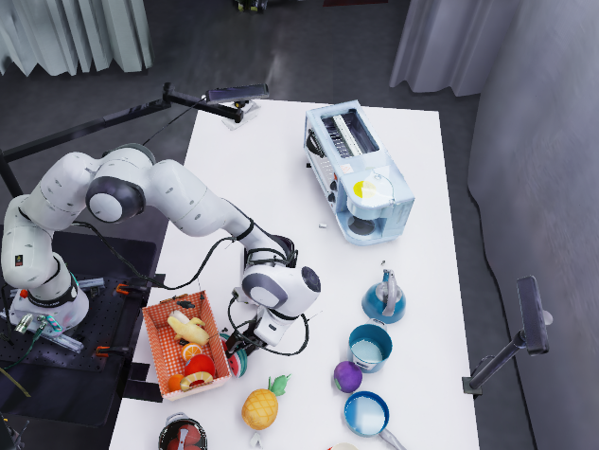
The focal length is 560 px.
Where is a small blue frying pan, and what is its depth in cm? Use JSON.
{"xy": [376, 416], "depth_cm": 142.0}
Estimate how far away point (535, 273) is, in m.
2.147
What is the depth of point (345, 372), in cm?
142.9
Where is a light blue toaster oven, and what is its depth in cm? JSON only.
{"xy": [343, 175], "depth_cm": 164.0}
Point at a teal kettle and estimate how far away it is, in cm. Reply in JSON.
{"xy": [390, 310], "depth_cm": 151.5}
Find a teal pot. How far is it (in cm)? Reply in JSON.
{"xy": [373, 343], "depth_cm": 154.2}
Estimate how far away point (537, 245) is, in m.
2.134
